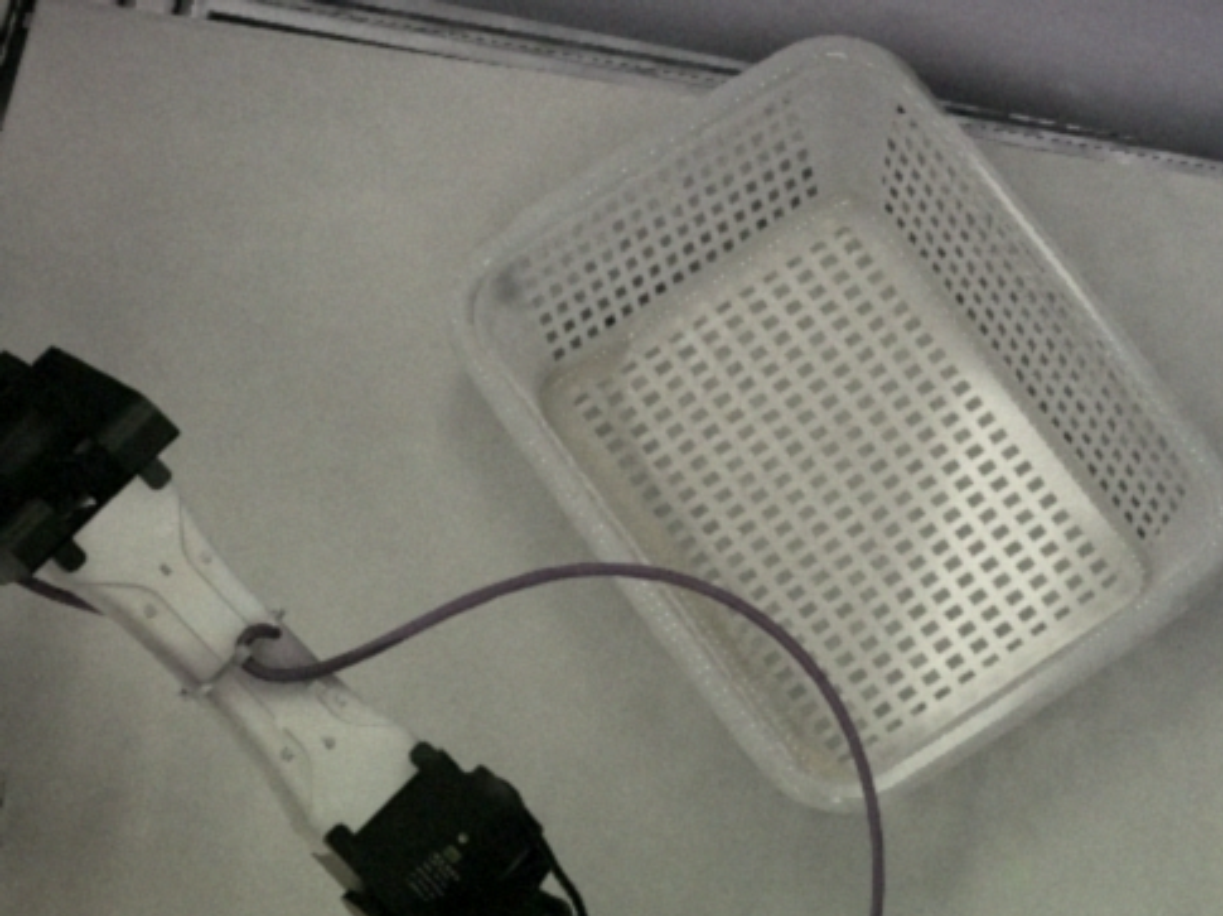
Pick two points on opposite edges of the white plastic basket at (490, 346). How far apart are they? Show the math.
True span: about 35.6 cm
Edge pixels: (632, 140), (1053, 701)
Apparent span = sqrt((1053 - 632)^2 + (701 - 140)^2) = 701 px
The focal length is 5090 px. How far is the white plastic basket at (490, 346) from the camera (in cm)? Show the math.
Distance = focal length * true span / apparent span = 5090 * 35.6 / 701 = 258.5 cm
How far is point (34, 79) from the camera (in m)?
2.658
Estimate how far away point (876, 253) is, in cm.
260.3
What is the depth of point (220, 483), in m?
2.570
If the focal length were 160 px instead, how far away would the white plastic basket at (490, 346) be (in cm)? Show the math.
Distance = focal length * true span / apparent span = 160 * 35.6 / 701 = 8.1 cm
